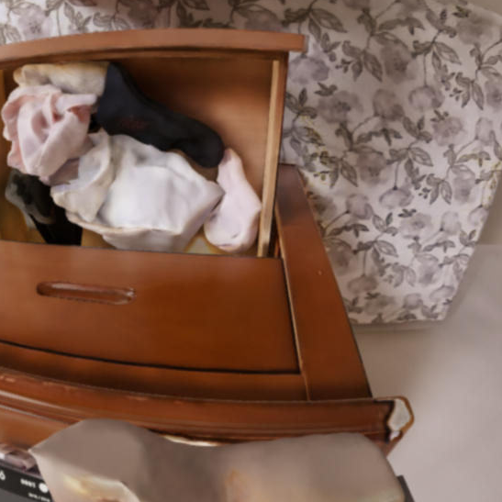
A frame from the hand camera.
Does aligning the hand with the pale pink garment at <232, 234> involve moving right? Reply YES or NO.
Answer: NO
Is the fingertip distance to the white crumpled cloth garment at <67, 195> shorter than 190 mm? Reply YES or NO.
Answer: NO
What's the left-right and up-down distance between where the gripper is pointing and the pale pink crumpled garment at <40, 111>?
Answer: left 216 mm, up 122 mm
